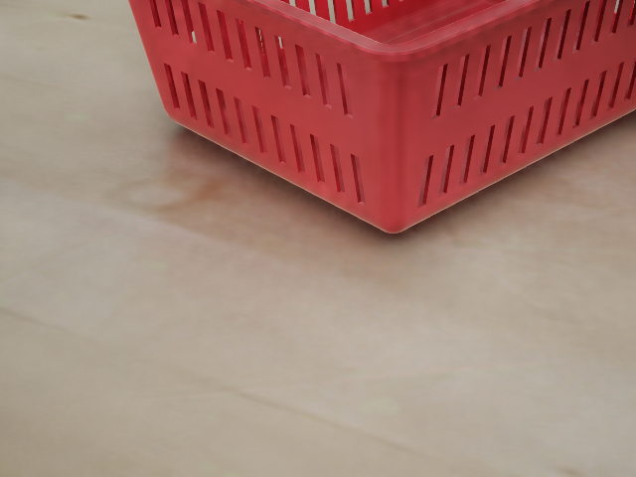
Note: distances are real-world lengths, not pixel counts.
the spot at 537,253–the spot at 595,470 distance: 3.0 inches
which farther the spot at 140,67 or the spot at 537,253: The spot at 140,67
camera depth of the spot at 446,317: 13.4 inches
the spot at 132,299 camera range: 13.7 inches
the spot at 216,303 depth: 13.6 inches
